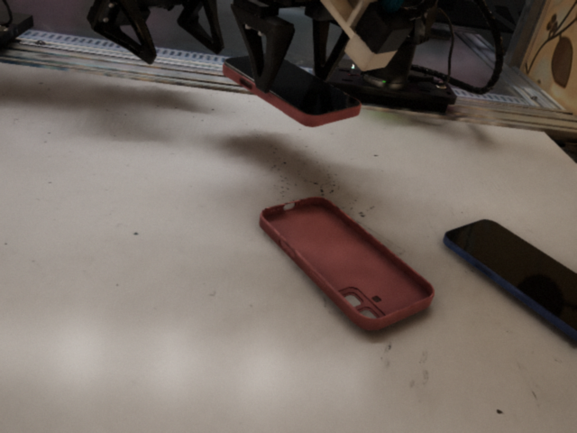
- Tell me how much more distant the spot at pixel x=1, y=121 is than the spot at pixel x=568, y=316. In m, please.
= 0.141
- Give the depth of the black phone seen at x=304, y=87 relative to the camera. In m, please.
= 0.513
- quick q: the spot at pixel x=15, y=15 under 2 m from the cam? Return a boolean.
= true
- Farther one, the spot at pixel x=352, y=140 or the spot at pixel x=123, y=175?
= spot at pixel x=352, y=140
- the spot at pixel x=113, y=383 further from lens than the spot at pixel x=186, y=8
Return a boolean.
= false
- How far from the spot at pixel x=113, y=383 is the black phone seen at x=304, y=87 in m?
= 0.332
